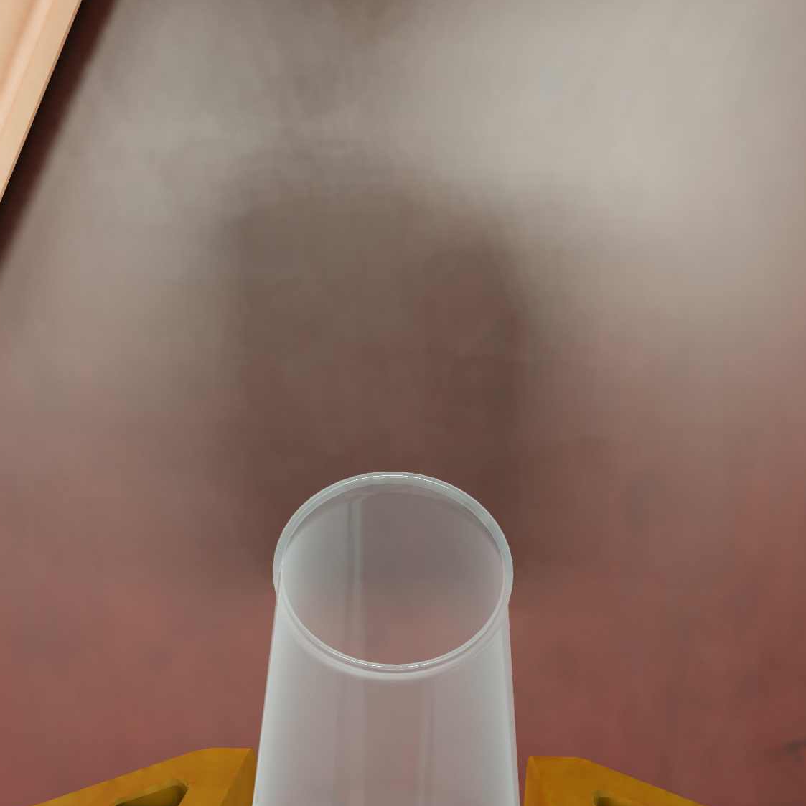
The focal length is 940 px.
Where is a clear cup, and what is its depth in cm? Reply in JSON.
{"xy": [420, 769], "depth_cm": 7.9}
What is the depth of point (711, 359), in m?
0.146
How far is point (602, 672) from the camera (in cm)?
17.0
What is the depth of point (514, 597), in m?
0.164
